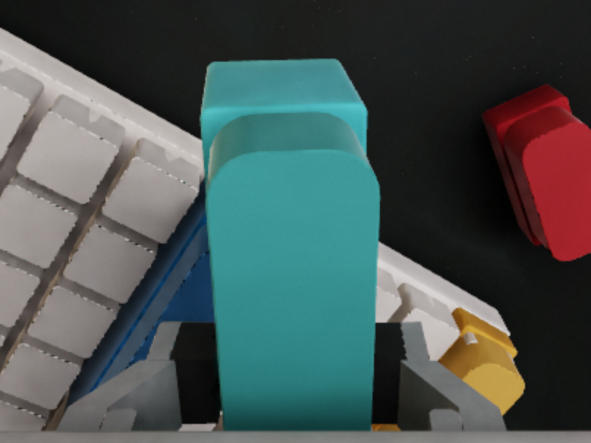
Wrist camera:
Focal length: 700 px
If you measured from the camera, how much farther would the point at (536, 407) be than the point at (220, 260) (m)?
0.261 meters
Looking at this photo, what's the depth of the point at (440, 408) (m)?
0.140 meters
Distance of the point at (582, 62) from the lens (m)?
0.292 meters
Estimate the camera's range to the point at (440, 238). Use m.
0.327 meters
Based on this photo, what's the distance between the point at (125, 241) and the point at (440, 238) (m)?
0.144 meters
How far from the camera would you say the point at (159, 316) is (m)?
0.242 meters
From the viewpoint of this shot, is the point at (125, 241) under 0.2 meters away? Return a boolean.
false
